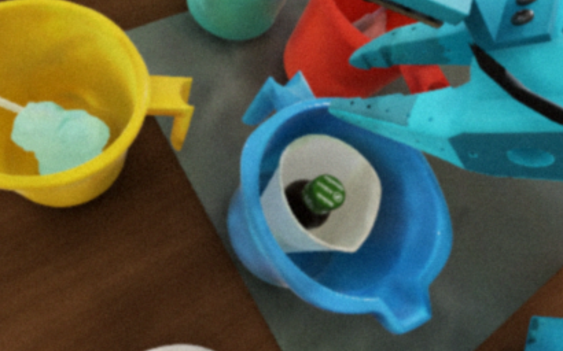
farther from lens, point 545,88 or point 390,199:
point 390,199
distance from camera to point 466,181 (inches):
17.0
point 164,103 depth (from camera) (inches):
8.5
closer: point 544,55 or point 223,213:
point 544,55
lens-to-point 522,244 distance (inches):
17.0
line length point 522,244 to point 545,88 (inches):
14.0
